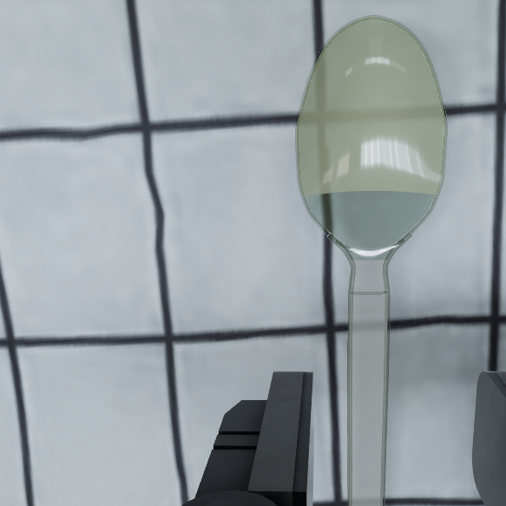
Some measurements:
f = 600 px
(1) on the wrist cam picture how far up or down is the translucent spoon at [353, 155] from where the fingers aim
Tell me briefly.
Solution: Looks like 0.044 metres up.
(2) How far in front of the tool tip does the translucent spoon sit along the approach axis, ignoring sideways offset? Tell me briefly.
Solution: Still 0.040 metres.
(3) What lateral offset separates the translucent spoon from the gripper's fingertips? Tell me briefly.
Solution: Should be 0.006 metres left.
